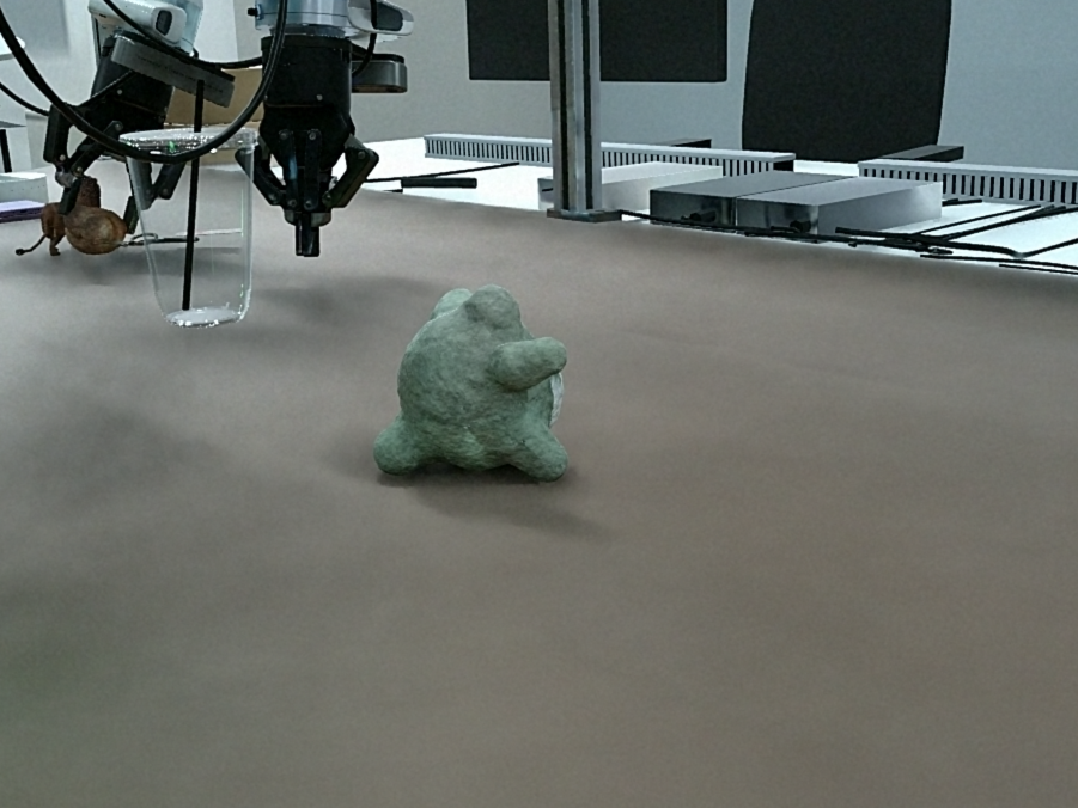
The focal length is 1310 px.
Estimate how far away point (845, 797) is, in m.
0.370
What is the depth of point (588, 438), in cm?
69.9
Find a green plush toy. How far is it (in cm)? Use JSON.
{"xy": [456, 392], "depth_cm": 61.3}
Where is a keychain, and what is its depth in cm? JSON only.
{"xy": [108, 237], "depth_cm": 126.2}
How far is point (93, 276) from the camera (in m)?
1.229
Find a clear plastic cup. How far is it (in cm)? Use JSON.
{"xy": [218, 219], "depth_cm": 96.5}
